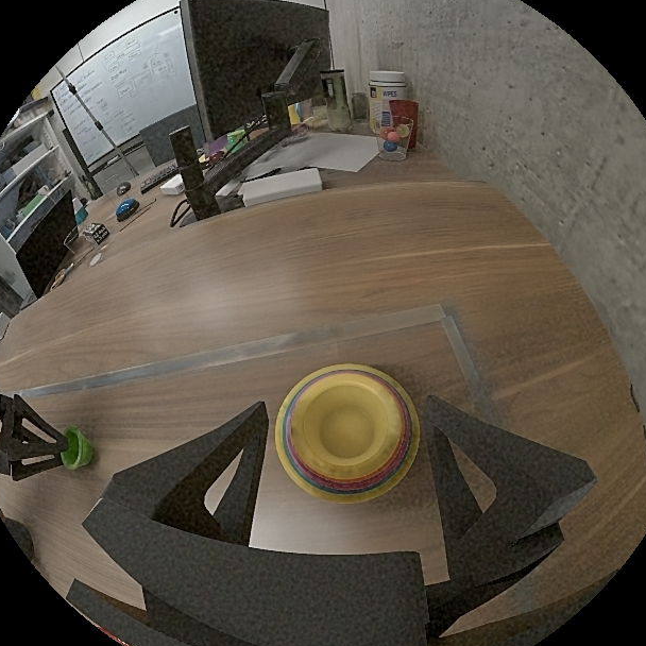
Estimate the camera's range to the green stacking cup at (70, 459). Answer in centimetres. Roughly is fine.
17
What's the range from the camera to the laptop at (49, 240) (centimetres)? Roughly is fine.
47
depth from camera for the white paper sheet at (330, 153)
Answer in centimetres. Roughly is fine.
57
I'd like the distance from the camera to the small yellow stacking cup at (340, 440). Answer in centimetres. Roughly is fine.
14
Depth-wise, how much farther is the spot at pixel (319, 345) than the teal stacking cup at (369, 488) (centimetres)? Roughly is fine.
11
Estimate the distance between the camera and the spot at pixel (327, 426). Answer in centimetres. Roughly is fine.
15
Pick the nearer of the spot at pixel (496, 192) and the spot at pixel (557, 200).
spot at pixel (557, 200)
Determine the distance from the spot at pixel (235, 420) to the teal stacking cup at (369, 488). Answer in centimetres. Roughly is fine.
8
